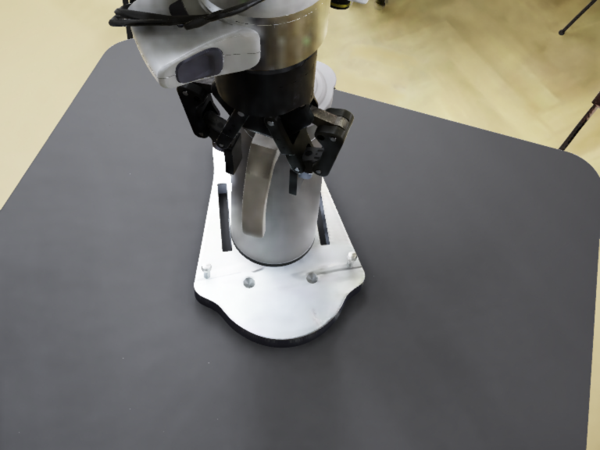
farther from camera: the spot at pixel (137, 88) or the spot at pixel (526, 418)? -> The spot at pixel (137, 88).
What's the camera's distance to the metal mounting plate at (310, 295) in inches? A rough figure will do. Spell it out. -> Thirty-one inches.
Compute the norm of the vector from the metal mounting plate at (310, 295) to the spot at pixel (161, 412). I need it in inches. A rough figure will do. Spell it out. -> Eight inches.
Of the spot at pixel (82, 408) and the spot at pixel (492, 138), which one is farther from the camera? -> The spot at pixel (492, 138).
Estimate the distance from the camera to the spot at pixel (161, 412). I need it in inches. A rough figure will do. Spell it out. -> Twenty-eight inches.
Measure how far the spot at pixel (139, 56) and the spot at pixel (82, 408) are from each other. I need it in inches. A rough figure will do. Spell it out. -> Twenty inches.
What is the true 3D distance from the spot at pixel (137, 88) to the spot at pixel (526, 418) in inches? A rough figure will do. Spell it out. -> Twenty-five inches.
